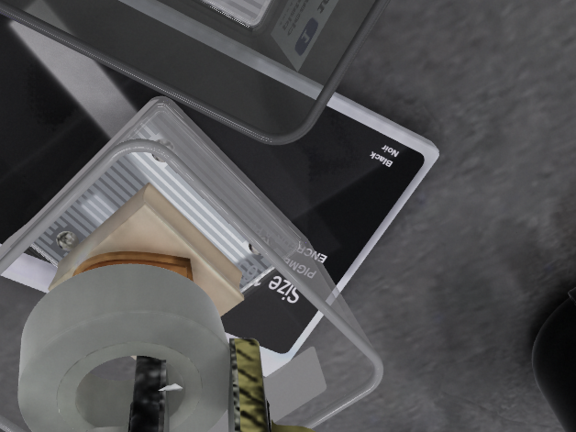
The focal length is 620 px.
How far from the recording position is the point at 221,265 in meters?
0.229

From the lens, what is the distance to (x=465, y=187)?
10.24 inches

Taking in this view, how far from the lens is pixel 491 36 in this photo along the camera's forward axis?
0.769 ft

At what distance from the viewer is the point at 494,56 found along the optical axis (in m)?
0.237

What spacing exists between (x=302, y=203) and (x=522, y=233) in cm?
9.8

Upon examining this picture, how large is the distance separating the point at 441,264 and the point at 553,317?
0.053 m

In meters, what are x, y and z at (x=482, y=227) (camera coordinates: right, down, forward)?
(0.077, 0.006, 0.269)

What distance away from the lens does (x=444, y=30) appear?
0.232m

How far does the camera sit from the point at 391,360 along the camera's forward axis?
29.7 centimetres

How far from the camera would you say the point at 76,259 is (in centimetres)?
21.2

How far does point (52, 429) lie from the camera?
0.471 feet

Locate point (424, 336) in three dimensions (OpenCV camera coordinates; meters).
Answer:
(0.061, 0.056, 0.292)

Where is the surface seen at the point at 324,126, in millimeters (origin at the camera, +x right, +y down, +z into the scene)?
(11, -30, 222)

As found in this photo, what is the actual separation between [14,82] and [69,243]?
0.196 feet

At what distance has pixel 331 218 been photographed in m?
0.239
